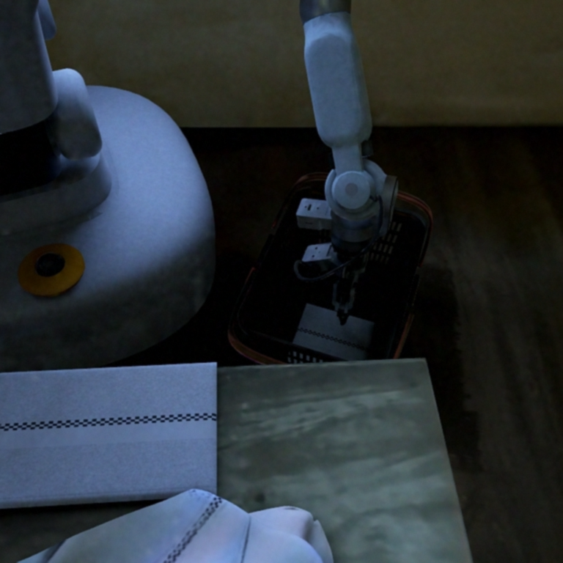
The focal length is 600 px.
Depth check: which is nearer the camera, the point at (20, 123) or the point at (30, 531)? -> point at (30, 531)
I'm wondering how far the point at (20, 123) is from the point at (24, 158). [inches] Digits only. -> 3.0
Estimate how far from the lens the point at (381, 484) is. [inches] Digits only. -> 23.5
Estimate the camera's range to the point at (314, 0). [inches] Digits only. -> 32.7
Give me the range from the camera to the point at (262, 453). [inches] Digits only. -> 24.2
